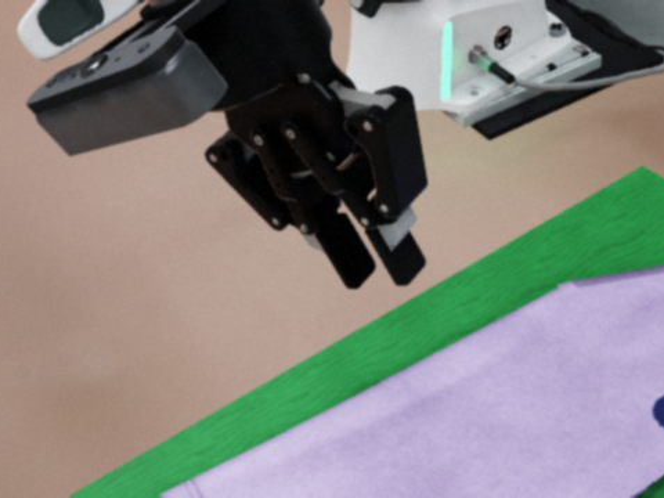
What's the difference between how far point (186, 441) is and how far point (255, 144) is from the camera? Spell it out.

Nine centimetres

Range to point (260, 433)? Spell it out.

Sixty-two centimetres

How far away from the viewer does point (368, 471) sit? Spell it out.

Fifty-eight centimetres

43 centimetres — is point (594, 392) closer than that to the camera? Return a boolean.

False

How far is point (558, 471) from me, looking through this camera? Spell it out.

Fifty-seven centimetres

